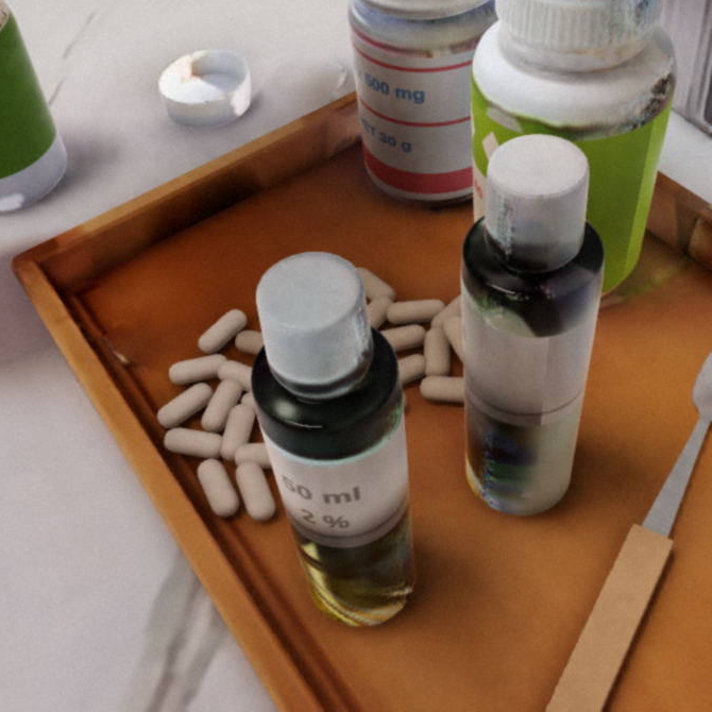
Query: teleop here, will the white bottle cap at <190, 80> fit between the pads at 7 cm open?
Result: Yes
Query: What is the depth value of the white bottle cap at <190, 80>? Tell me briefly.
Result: It's 42 cm away.
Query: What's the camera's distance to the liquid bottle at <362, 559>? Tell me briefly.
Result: The camera is 21 cm from the liquid bottle at <362, 559>.
